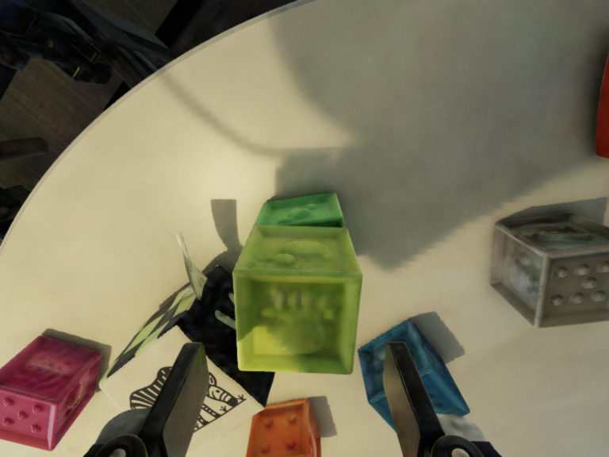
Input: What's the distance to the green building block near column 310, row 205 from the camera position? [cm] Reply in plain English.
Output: The distance between the lens and the green building block near column 310, row 205 is 21.4 cm.
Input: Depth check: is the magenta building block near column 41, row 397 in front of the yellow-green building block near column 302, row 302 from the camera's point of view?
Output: no
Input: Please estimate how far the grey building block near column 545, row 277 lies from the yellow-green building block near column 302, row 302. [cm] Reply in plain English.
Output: Measured in 3D, the distance from the grey building block near column 545, row 277 to the yellow-green building block near column 302, row 302 is 15.4 cm.
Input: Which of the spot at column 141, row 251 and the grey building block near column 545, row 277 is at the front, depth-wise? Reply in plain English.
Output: Out of the spot at column 141, row 251 and the grey building block near column 545, row 277, closest to the camera is the grey building block near column 545, row 277.
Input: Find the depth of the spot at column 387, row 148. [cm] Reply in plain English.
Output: The photo places the spot at column 387, row 148 at a depth of 21.8 cm.
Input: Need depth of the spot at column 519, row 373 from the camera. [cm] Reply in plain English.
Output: Measured from the camera, the spot at column 519, row 373 is 28.8 cm away.
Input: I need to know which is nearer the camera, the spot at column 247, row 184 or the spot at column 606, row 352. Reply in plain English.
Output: Between the spot at column 247, row 184 and the spot at column 606, row 352, the lens is nearest to the spot at column 247, row 184.
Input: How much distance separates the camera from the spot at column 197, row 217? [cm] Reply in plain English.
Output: The estimated depth of the spot at column 197, row 217 from the camera is 23.8 cm.
